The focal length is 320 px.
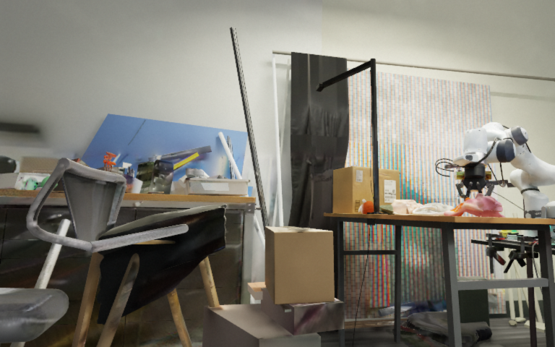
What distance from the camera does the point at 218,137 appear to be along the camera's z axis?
255.6 centimetres

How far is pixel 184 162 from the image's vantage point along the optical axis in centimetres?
246.8

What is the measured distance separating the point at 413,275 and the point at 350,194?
3.547 ft

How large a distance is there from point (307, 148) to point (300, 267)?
147.5cm

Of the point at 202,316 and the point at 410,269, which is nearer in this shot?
the point at 202,316

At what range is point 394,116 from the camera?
110.79 inches

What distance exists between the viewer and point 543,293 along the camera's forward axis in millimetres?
1329

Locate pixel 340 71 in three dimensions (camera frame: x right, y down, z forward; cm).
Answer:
(51.7, -83.9, 267.0)

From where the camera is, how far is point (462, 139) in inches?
115.13

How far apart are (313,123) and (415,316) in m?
1.711

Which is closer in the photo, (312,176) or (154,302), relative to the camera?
(154,302)

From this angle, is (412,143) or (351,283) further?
(412,143)

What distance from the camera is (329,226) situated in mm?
2479

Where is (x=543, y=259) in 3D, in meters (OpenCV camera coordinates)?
(1.103, 0.358, 1.338)

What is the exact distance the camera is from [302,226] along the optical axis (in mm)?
2420

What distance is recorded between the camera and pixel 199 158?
99.44 inches

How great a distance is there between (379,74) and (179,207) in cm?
207.5
